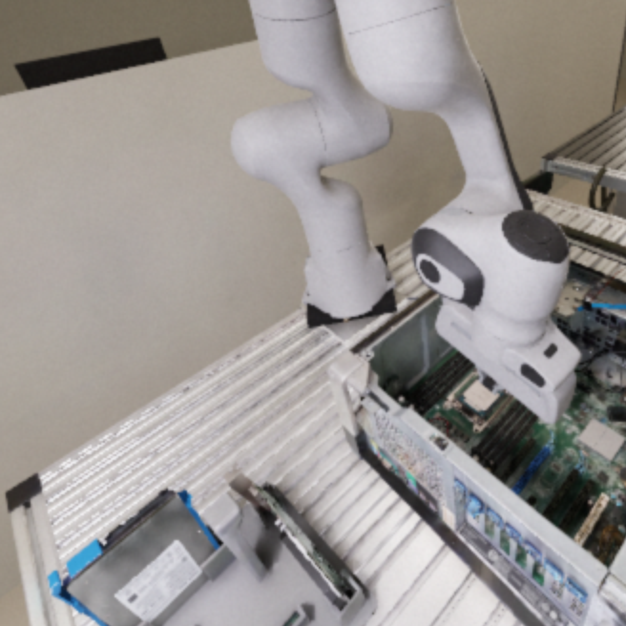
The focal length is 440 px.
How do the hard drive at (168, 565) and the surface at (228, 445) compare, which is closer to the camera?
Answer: hard drive at (168, 565)
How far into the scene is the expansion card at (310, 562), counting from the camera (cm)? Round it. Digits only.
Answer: 52
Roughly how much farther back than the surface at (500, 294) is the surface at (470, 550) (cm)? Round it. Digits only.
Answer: 10
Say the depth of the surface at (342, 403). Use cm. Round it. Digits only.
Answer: 60
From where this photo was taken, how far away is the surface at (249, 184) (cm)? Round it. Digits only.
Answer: 141
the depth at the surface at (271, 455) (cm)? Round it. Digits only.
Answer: 72
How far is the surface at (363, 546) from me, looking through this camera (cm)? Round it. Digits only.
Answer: 59
